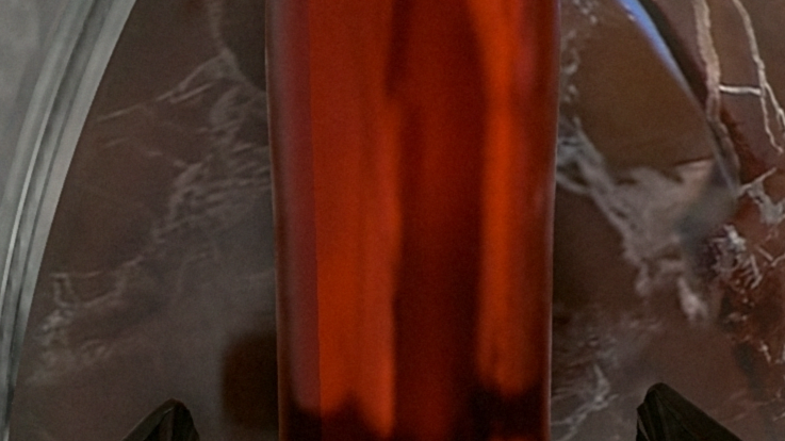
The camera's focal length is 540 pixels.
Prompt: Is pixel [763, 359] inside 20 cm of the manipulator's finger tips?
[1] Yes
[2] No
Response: 1

